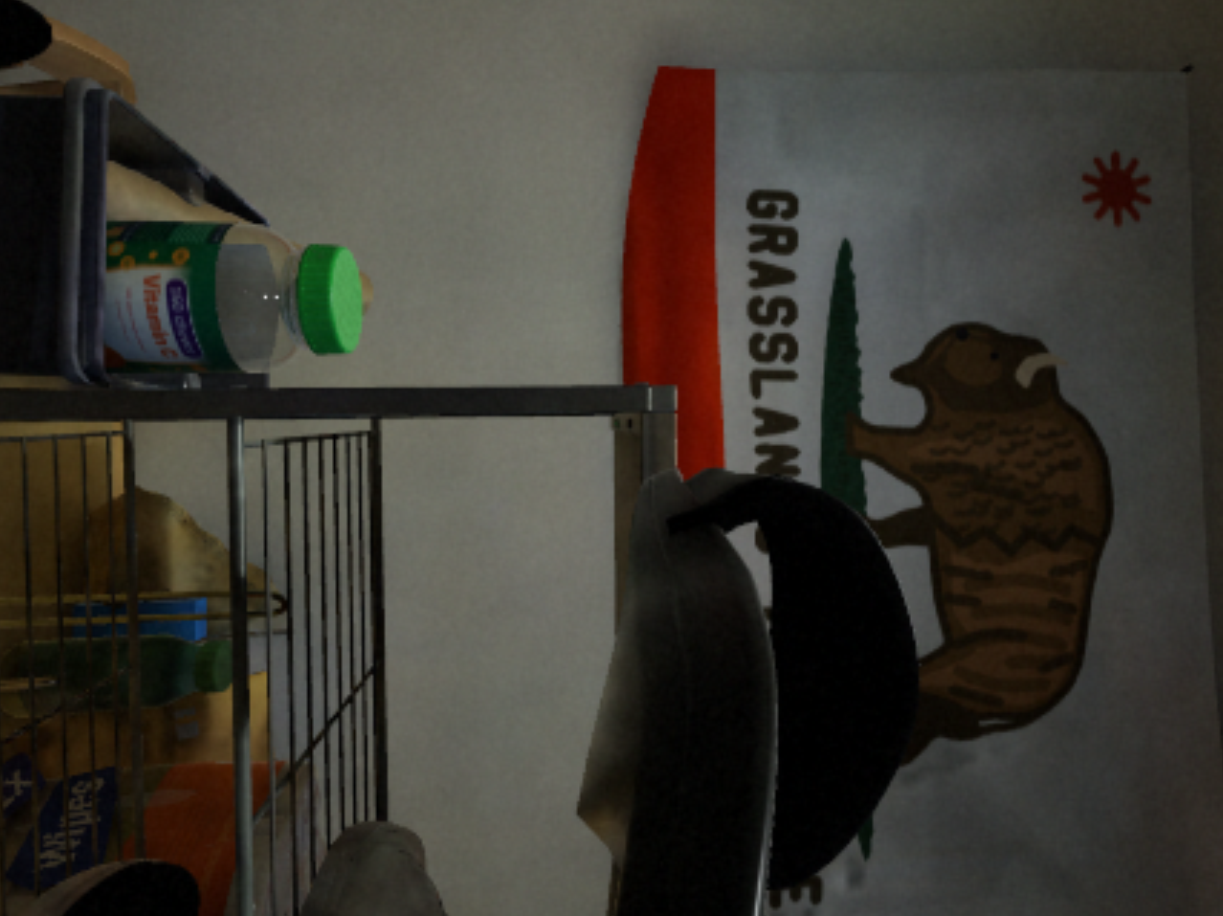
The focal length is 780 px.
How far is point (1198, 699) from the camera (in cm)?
120.3
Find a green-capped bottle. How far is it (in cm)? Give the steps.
Position in the image: (156, 302)
Edge pixels: (208, 221), (208, 373)
Span in the image = 373 - 221 = 152 px
Real span ≈ 7.7 cm
Depth = focal length × real span / span in the image = 780 × 7.7 / 152 = 39.5 cm
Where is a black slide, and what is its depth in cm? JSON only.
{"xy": [690, 710], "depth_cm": 10.8}
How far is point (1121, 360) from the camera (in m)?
1.20
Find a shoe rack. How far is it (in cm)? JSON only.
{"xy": [647, 412], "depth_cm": 39.8}
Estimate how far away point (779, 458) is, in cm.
113.1
